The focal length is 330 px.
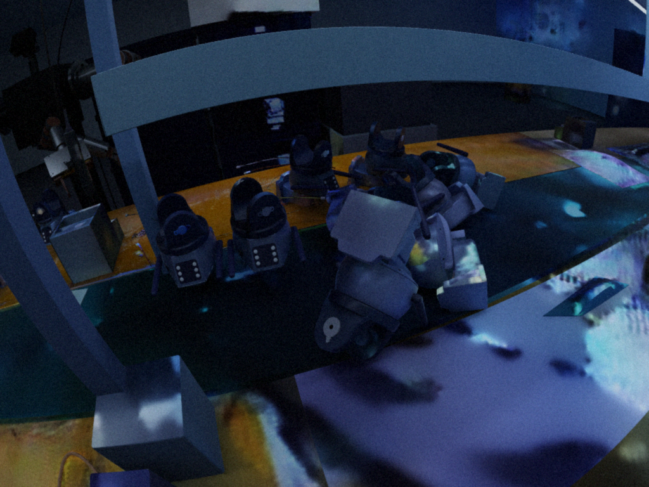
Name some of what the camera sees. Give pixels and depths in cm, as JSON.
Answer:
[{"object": "grey box-shaped machine", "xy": [95, 251], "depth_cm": 64.4}]

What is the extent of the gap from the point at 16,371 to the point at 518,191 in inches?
54.22

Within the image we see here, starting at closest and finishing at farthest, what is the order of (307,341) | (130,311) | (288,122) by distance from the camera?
1. (307,341)
2. (130,311)
3. (288,122)

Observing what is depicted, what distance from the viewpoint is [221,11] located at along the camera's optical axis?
4.139 ft

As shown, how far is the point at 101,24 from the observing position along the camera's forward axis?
1.234 feet

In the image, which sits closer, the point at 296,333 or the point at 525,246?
the point at 296,333

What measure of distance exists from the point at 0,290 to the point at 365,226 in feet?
3.566

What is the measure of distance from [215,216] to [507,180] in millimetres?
906

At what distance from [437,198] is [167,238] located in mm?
515

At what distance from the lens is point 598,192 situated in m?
0.849

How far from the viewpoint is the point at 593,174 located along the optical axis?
0.977 metres

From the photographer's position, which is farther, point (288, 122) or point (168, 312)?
point (288, 122)

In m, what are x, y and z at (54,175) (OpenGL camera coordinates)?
(-0.787, 0.197, -0.712)

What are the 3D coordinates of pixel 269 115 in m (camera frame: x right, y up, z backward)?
(-0.301, 0.692, -1.667)

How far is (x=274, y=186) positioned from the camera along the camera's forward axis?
998mm

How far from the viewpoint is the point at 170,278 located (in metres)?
0.660

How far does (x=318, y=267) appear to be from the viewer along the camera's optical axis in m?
0.654

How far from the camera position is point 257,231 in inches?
21.71
